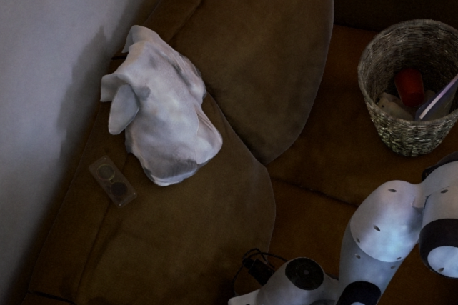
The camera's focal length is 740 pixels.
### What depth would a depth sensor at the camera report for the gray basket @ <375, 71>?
6 feet, roughly.

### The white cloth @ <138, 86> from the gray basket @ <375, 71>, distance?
I'd say 2 feet.

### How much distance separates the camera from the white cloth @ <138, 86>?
5 feet, roughly.

